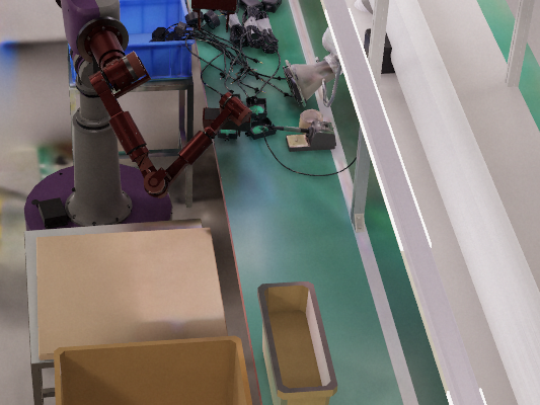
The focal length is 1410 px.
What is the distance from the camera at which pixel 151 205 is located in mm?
5363

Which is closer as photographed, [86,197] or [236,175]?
[236,175]

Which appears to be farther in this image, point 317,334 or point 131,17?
point 131,17

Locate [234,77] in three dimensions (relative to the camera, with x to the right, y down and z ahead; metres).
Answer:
(-0.130, -0.460, 5.176)

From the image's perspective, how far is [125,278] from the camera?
451.0 centimetres

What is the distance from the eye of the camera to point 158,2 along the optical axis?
5.606 m

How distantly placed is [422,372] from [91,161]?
1.629 m

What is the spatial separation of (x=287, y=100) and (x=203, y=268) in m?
0.824

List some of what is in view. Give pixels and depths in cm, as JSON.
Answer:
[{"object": "open container", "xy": [296, 352], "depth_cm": 390.5}, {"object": "flexible tube", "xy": [313, 77], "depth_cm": 497.1}]

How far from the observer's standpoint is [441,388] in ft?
13.181

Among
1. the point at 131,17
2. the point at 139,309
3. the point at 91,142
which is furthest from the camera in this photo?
the point at 131,17

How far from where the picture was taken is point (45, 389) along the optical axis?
4808mm

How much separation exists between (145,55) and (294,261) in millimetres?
1334

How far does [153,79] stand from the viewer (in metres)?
5.439

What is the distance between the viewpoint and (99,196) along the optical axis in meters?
5.196

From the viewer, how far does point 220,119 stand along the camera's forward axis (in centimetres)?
454.8

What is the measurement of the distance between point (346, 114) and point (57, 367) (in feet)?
5.151

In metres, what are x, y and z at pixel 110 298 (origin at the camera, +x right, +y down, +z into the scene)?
(-0.502, 0.302, 4.438)
